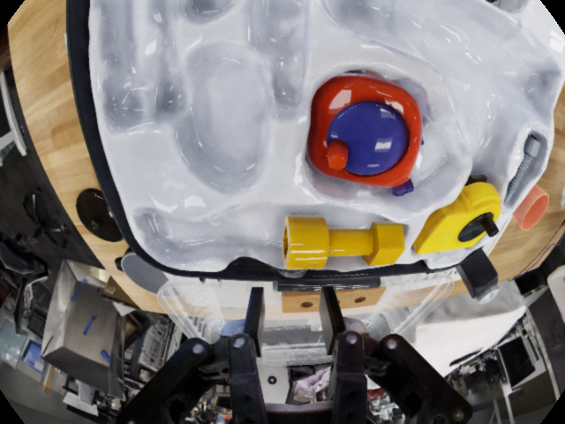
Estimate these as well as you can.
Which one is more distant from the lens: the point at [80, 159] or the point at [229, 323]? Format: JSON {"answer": "point at [80, 159]"}
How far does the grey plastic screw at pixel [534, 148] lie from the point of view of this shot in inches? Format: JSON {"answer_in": 2.9}
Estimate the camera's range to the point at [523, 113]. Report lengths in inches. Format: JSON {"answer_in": 2.8}
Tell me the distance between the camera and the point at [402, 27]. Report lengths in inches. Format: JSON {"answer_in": 3.0}
